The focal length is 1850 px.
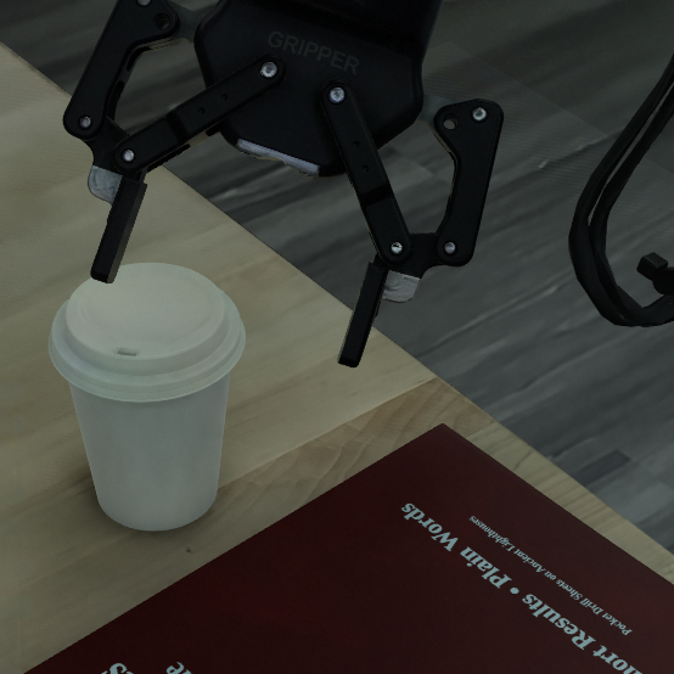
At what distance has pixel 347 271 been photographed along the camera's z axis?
2448 mm

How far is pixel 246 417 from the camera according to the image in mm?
876

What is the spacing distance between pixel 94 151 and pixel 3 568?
22.3cm

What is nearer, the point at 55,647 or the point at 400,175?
the point at 55,647

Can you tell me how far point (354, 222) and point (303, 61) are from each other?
1.888 m

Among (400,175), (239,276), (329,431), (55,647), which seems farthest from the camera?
(400,175)

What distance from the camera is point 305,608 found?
0.728 metres

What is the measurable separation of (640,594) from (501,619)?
58mm

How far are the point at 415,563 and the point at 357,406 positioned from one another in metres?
0.149

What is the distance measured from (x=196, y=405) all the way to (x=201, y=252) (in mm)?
224

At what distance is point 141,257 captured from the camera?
0.977 meters

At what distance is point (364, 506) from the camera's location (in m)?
0.775

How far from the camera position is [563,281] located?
2.439 meters

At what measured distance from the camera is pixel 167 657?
2.320ft

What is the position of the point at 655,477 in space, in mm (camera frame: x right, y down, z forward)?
(368, 163, 2142)

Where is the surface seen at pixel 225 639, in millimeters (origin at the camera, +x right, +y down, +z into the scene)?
(-43, 117, 715)

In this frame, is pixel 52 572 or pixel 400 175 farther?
pixel 400 175

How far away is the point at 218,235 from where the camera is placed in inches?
39.13

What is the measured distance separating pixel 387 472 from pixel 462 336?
1559mm

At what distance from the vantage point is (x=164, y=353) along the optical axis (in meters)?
0.749

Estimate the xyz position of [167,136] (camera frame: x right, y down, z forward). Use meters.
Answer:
(-0.060, -0.070, 0.651)

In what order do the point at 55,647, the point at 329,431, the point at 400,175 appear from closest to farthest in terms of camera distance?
the point at 55,647
the point at 329,431
the point at 400,175

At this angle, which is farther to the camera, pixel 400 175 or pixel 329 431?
pixel 400 175
